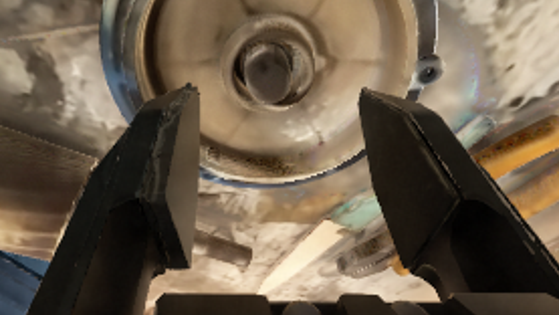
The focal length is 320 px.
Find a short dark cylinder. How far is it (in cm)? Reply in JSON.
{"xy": [265, 59], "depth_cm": 10.6}
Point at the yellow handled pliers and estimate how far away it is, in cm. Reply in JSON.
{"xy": [547, 138], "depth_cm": 13.7}
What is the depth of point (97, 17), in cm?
11.6
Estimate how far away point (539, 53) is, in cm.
12.7
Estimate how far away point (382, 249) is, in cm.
18.4
